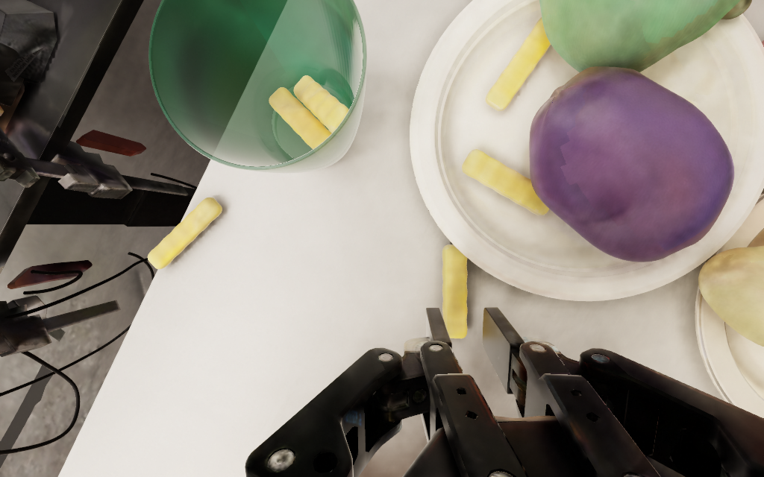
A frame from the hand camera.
Input: Judging by the image, how wide do you think the purple rounded toy @ (661,160) is? A rough figure will do.
Output: About 3 inches.
Input: Of the yellow stick @ (187,228) and the purple rounded toy @ (661,160), which one is farther from the camera?
Output: The yellow stick.
